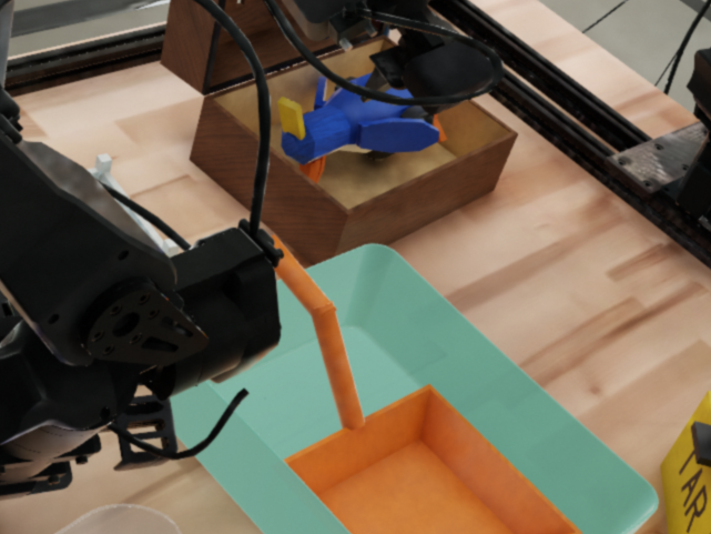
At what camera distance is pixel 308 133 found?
0.944 metres

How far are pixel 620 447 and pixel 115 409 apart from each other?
1.422 feet

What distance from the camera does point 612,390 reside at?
0.925 metres

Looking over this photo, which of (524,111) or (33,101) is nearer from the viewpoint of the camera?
(33,101)

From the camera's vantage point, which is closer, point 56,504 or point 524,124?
point 56,504

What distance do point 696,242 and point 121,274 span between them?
0.684m

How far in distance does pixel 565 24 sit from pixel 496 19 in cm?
7.8

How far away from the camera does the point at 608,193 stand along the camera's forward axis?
1.108 metres

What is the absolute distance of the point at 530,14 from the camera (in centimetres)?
130.9

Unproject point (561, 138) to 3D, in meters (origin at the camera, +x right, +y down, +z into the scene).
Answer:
(0.177, -0.110, 1.138)

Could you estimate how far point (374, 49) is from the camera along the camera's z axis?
1.080 metres

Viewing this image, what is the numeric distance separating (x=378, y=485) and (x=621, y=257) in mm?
348

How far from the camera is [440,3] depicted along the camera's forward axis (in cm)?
126.0

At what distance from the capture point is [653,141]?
1141 mm

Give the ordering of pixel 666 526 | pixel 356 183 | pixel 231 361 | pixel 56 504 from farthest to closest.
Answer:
pixel 356 183 > pixel 666 526 > pixel 56 504 > pixel 231 361

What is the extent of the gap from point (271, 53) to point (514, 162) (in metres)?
0.230

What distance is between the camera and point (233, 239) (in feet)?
1.971

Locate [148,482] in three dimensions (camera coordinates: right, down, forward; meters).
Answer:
(-0.117, 0.122, 0.756)

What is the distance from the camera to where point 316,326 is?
78.4 cm

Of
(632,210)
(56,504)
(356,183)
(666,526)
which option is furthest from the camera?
(632,210)

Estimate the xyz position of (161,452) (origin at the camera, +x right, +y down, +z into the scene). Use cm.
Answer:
(-9.3, 8.9, 64.3)

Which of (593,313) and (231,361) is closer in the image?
(231,361)

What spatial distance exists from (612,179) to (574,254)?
0.374 ft
